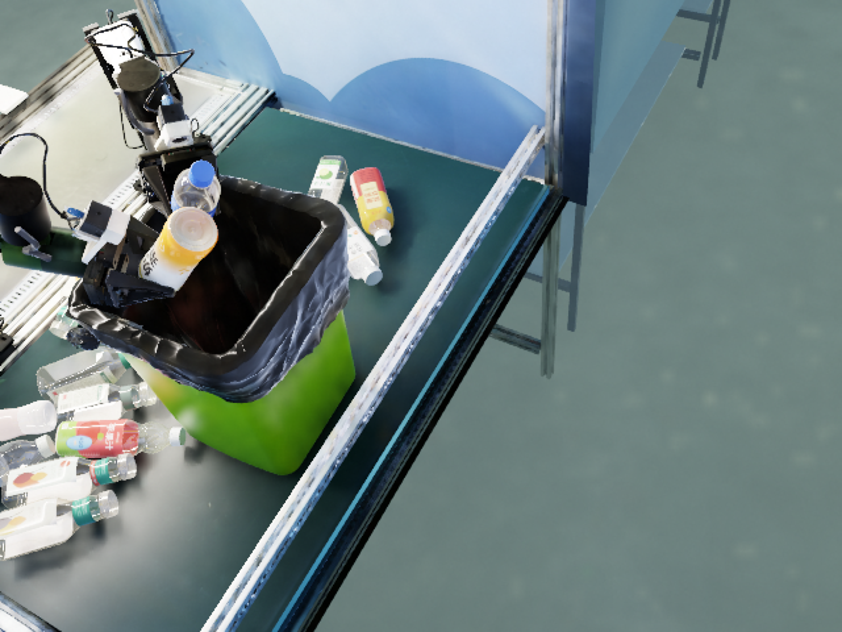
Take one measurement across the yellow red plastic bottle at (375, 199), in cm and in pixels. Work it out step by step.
Physical size ≈ 6.4 cm
Edges: (356, 206), (387, 196)
Apparent size = √((387 − 356)² + (206 − 196)²) = 33 px
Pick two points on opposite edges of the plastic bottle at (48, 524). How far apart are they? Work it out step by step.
Physical size ≈ 7.3 cm
Edges: (41, 499), (55, 544)
Apparent size = √((55 − 41)² + (544 − 499)²) = 47 px
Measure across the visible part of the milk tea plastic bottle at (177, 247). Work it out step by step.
Physical size ≈ 5.4 cm
Edges: (159, 236), (199, 261)
Apparent size = √((199 − 159)² + (261 − 236)²) = 47 px
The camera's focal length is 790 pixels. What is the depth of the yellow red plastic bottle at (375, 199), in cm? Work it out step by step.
Distance = focal length × physical size / apparent size = 790 × 6.4 / 33 = 153.2 cm
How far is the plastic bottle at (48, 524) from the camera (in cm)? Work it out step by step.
Distance = focal length × physical size / apparent size = 790 × 7.3 / 47 = 122.7 cm
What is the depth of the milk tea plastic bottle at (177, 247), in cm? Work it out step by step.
Distance = focal length × physical size / apparent size = 790 × 5.4 / 47 = 90.8 cm
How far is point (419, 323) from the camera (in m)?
1.310
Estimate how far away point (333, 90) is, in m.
1.800
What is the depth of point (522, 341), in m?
2.114
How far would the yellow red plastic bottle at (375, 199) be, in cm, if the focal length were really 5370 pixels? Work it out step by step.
Distance = focal length × physical size / apparent size = 5370 × 6.4 / 33 = 1041.5 cm
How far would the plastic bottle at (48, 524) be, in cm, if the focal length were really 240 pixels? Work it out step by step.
Distance = focal length × physical size / apparent size = 240 × 7.3 / 47 = 37.3 cm
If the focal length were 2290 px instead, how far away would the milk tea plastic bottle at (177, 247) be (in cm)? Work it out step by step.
Distance = focal length × physical size / apparent size = 2290 × 5.4 / 47 = 263.1 cm
